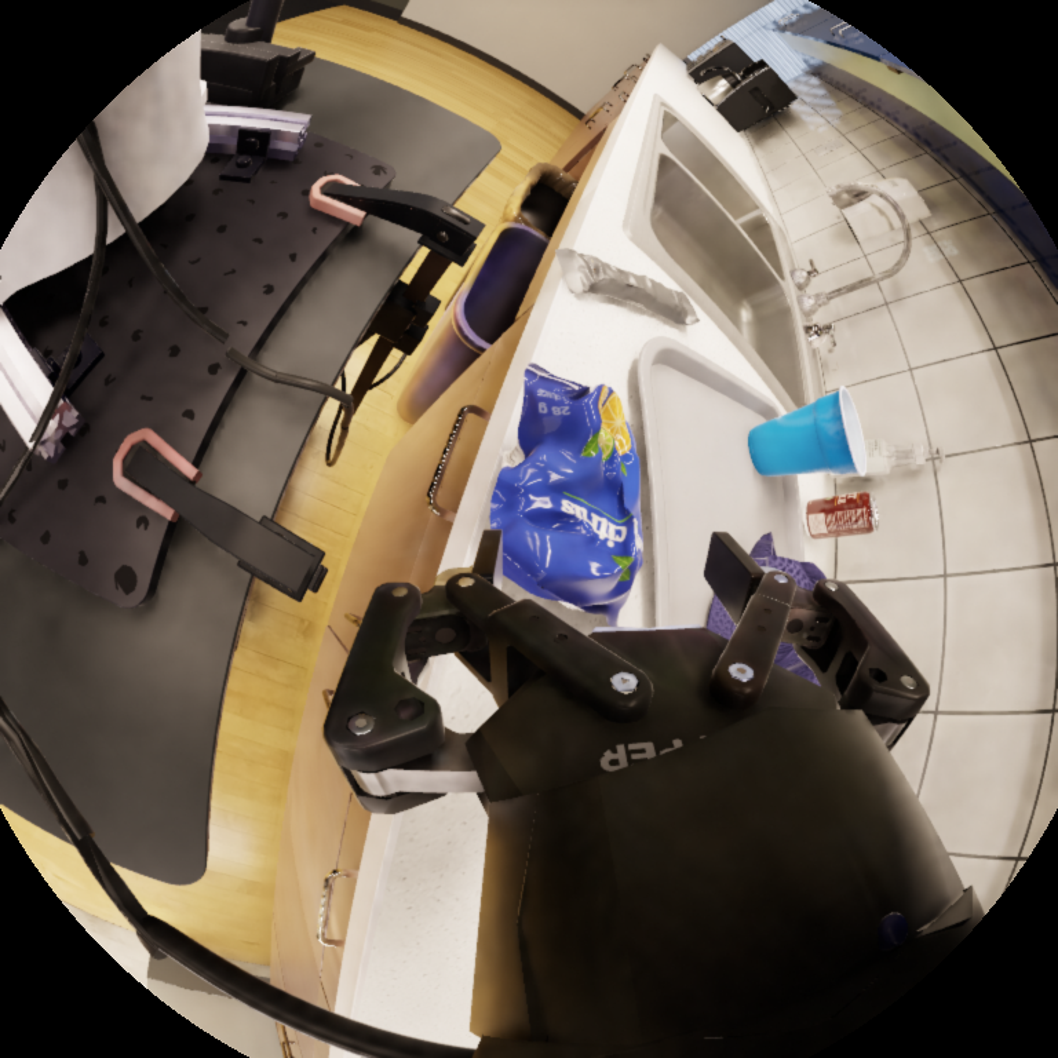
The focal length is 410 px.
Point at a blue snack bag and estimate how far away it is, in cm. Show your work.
Location: (572, 464)
Opposite edges: (547, 598), (606, 385)
Span in the image = sqrt((606 - 547)^2 + (598 - 385)^2) = 221 px
Real span: about 10.5 cm
Distance from the camera = focal length * real span / span in the image = 410 * 10.5 / 221 = 19.5 cm
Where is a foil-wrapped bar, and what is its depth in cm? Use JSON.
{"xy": [637, 292], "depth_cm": 30.1}
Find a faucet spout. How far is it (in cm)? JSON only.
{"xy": [889, 272], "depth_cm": 48.8}
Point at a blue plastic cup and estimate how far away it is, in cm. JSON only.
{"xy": [803, 449], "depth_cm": 33.7}
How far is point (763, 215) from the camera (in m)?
0.758
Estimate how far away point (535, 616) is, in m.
0.093
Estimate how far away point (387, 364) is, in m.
1.059
